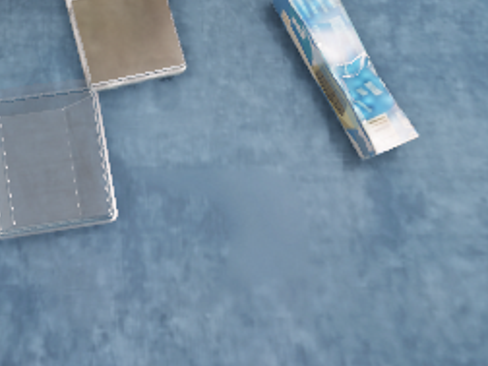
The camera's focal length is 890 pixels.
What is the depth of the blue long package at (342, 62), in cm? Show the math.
Real size ≈ 5.7 cm
Edges: (314, 79), (364, 50)
Size in the image = √((364 - 314)² + (79 - 50)²) = 58 px
Distance from the camera = focal length · real size / size in the image = 890 · 5.7 / 58 = 87.5 cm
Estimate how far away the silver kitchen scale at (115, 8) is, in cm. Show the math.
Real size ≈ 10.2 cm
Edges: (75, 39), (172, 15)
Size in the image = √((172 - 75)² + (39 - 15)²) = 100 px
Distance from the camera = focal length · real size / size in the image = 890 · 10.2 / 100 = 90.8 cm
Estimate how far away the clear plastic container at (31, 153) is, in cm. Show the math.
Real size ≈ 15.2 cm
Edges: (33, 83), (56, 229)
Size in the image = √((56 - 33)² + (229 - 83)²) = 148 px
Distance from the camera = focal length · real size / size in the image = 890 · 15.2 / 148 = 91.4 cm
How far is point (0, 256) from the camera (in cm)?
86.6
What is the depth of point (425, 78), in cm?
92.9
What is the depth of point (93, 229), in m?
0.88
